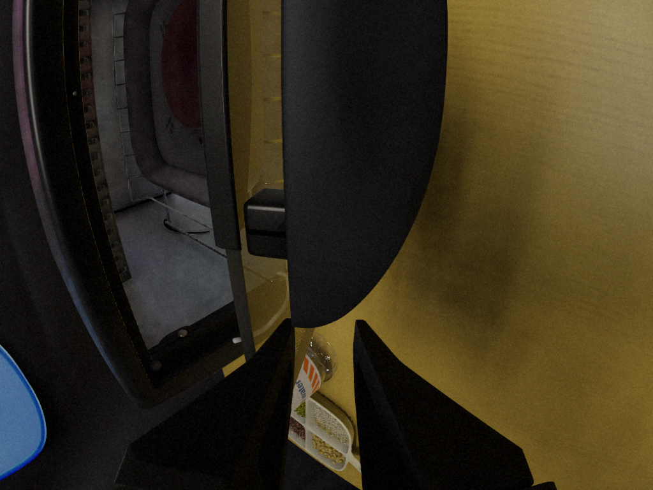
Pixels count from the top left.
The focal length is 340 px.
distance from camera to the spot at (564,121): 13.8 cm.
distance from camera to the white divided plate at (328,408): 36.6 cm.
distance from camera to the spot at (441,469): 4.0 cm.
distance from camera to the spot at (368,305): 28.3 cm.
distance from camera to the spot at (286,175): 6.0 cm.
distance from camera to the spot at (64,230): 9.0 cm.
